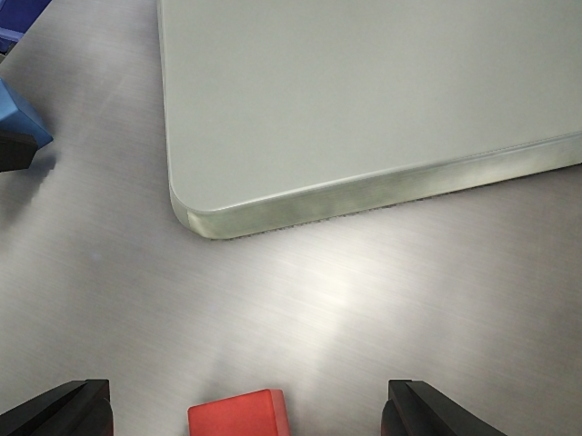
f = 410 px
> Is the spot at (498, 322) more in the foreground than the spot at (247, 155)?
Yes.
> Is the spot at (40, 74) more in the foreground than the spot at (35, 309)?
No.
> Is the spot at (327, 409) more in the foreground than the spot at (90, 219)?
Yes.
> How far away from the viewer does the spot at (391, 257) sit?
Approx. 221 mm.
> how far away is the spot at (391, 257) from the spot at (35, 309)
Approx. 206 mm.
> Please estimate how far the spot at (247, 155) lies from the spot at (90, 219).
Approx. 110 mm.
